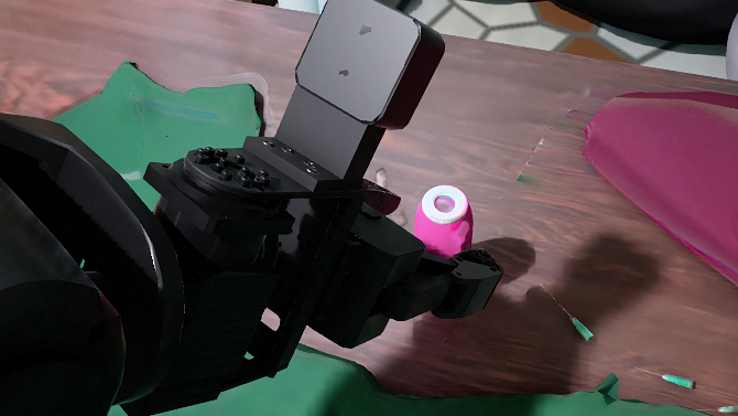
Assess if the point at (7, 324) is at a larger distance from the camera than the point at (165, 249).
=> No
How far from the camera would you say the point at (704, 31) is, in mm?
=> 1508 millimeters
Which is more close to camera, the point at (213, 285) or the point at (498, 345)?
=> The point at (213, 285)
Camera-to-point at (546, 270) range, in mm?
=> 578 millimeters
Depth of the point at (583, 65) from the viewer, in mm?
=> 698 millimeters
